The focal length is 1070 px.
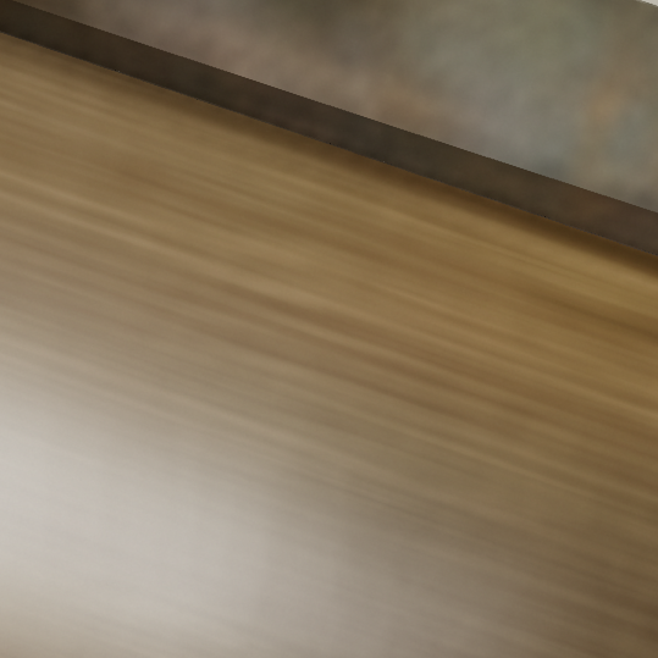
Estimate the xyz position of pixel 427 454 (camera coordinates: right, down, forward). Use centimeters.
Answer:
(1.6, 2.0, 17.3)

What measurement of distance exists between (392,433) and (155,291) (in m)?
0.045

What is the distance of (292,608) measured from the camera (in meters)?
0.168

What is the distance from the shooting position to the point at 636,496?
171 millimetres

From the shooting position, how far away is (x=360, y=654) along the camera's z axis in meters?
0.167

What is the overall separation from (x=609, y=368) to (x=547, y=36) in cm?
5.9

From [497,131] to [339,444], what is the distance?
0.060 m

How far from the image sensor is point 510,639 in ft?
0.548

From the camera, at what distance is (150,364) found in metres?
0.176

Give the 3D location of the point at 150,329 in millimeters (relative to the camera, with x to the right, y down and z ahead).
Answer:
(-29, 0, 177)

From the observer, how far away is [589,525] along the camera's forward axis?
0.559ft

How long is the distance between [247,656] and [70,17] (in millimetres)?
110

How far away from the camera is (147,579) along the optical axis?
0.169m

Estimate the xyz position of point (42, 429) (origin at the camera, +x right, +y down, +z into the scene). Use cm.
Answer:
(-4.6, 1.6, 17.4)

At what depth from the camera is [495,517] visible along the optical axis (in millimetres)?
171

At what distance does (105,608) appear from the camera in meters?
0.168
